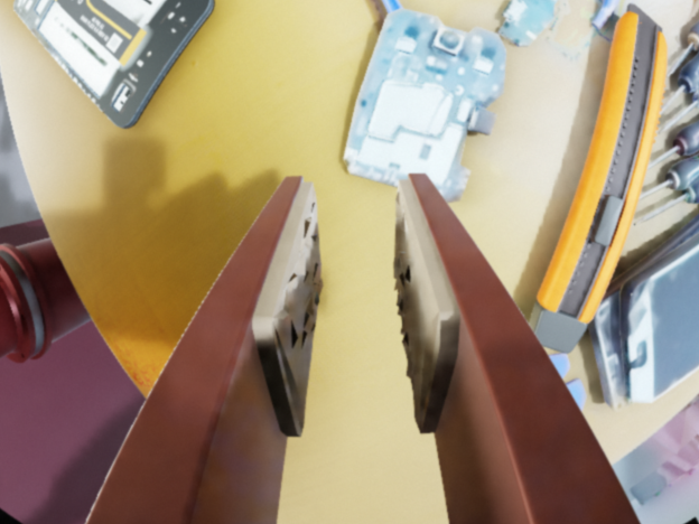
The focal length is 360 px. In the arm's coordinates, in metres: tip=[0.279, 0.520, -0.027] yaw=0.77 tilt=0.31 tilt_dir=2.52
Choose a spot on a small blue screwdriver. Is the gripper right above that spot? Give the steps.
Small blue screwdriver: at (687, 75)
Where the gripper would land: (368, 198)
Offset right in the picture ≈ 0.160 m
Offset up in the picture ≈ 0.061 m
Picture right, in the arm's axes = (cos(yaw), sin(yaw)) = (cos(0.77), sin(0.77)) = (0.718, 0.696)
Picture up, in the arm's axes = (-sin(yaw), cos(yaw)) = (-0.696, 0.718)
Move = offset right * picture right + offset up * picture up = 0.160 * (0.718, 0.696) + 0.061 * (-0.696, 0.718) = (0.072, 0.155) m
Goal = tip + move = (0.279, 0.520) + (0.072, 0.155) = (0.351, 0.675) m
Length of the move = sqrt(0.072^2 + 0.155^2) = 0.171 m
Lined up (within 0.02 m)? 0.171 >= 0.02, so no
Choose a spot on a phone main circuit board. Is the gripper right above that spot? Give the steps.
Phone main circuit board: at (403, 95)
Where the gripper would land: (368, 198)
Offset right in the picture ≈ 0.014 m
Offset up in the picture ≈ 0.039 m
Picture right, in the arm's axes = (cos(yaw), sin(yaw)) = (cos(0.77), sin(0.77)) = (0.718, 0.696)
Picture up, in the arm's axes = (-sin(yaw), cos(yaw)) = (-0.696, 0.718)
Move = offset right * picture right + offset up * picture up = 0.014 * (0.718, 0.696) + 0.039 * (-0.696, 0.718) = (-0.017, 0.038) m
Goal = tip + move = (0.279, 0.520) + (-0.017, 0.038) = (0.262, 0.558) m
Length of the move = sqrt((-0.017)^2 + 0.038^2) = 0.042 m
Lined up (within 0.02 m)? 0.042 >= 0.02, so no
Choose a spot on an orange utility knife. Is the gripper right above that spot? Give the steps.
Orange utility knife: at (635, 72)
Where the gripper would land: (368, 198)
Offset right in the picture ≈ 0.117 m
Offset up in the picture ≈ 0.056 m
Picture right, in the arm's axes = (cos(yaw), sin(yaw)) = (cos(0.77), sin(0.77)) = (0.718, 0.696)
Picture up, in the arm's axes = (-sin(yaw), cos(yaw)) = (-0.696, 0.718)
Move = offset right * picture right + offset up * picture up = 0.117 * (0.718, 0.696) + 0.056 * (-0.696, 0.718) = (0.045, 0.122) m
Goal = tip + move = (0.279, 0.520) + (0.045, 0.122) = (0.324, 0.642) m
Length of the move = sqrt(0.045^2 + 0.122^2) = 0.130 m
Lined up (within 0.02 m)? 0.130 >= 0.02, so no
